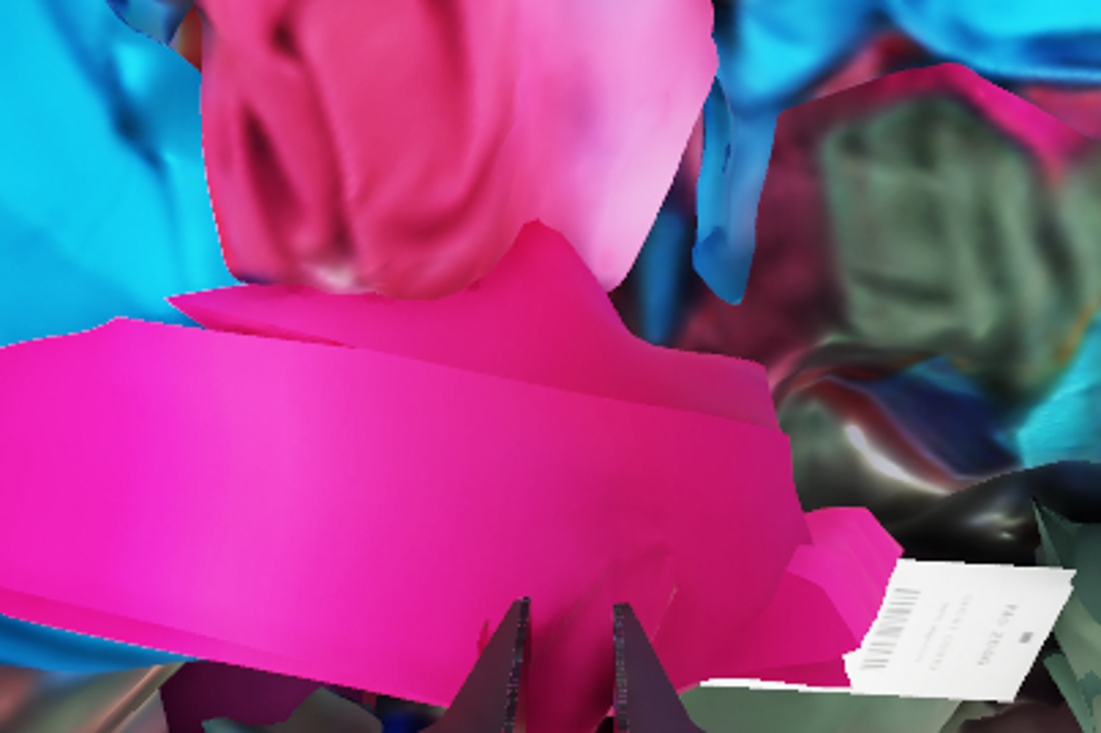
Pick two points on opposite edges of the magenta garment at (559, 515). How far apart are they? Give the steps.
True span ≈ 15.2 cm
Opposite edges: (39, 338), (874, 622)
Apparent span = √((874 − 39)² + (622 − 338)²) = 882 px
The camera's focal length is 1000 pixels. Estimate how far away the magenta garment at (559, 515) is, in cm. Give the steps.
Distance from the camera = focal length × true span / apparent span = 1000 × 15.2 / 882 = 17.2 cm
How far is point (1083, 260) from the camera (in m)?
0.22
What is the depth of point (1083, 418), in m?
0.24
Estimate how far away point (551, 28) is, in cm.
18.6
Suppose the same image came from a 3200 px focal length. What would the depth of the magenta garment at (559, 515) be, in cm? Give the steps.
Distance from the camera = focal length × true span / apparent span = 3200 × 15.2 / 882 = 55.1 cm
